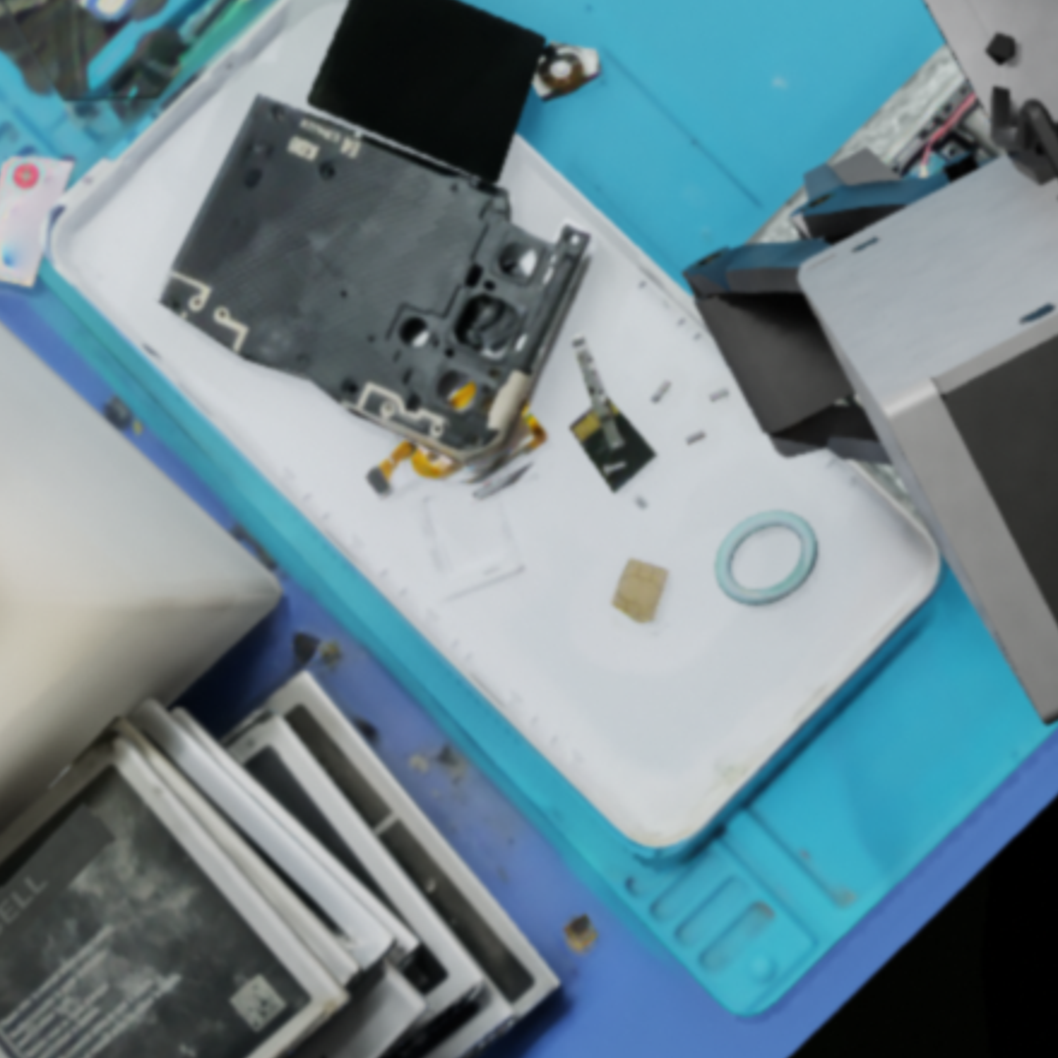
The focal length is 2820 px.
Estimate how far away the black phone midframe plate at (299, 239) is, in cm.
52.7
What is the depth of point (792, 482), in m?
0.521
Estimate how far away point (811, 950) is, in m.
0.516
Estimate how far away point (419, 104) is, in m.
0.523
